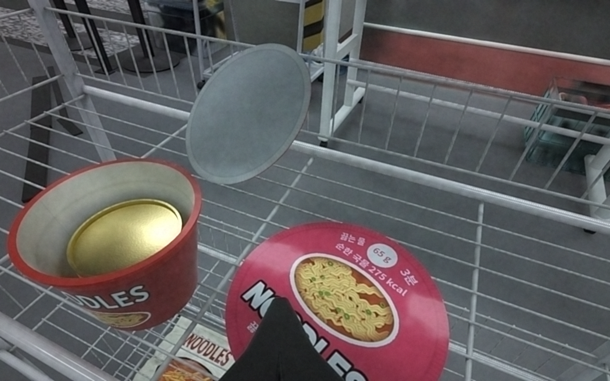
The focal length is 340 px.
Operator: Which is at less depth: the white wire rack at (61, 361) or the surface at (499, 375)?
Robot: The white wire rack at (61, 361).
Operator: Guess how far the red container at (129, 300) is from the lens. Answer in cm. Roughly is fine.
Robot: 18 cm.
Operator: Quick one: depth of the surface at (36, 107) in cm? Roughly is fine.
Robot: 152 cm.
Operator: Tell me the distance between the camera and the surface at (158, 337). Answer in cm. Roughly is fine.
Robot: 47 cm.
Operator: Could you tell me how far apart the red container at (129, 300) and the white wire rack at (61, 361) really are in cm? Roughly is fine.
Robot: 6 cm.
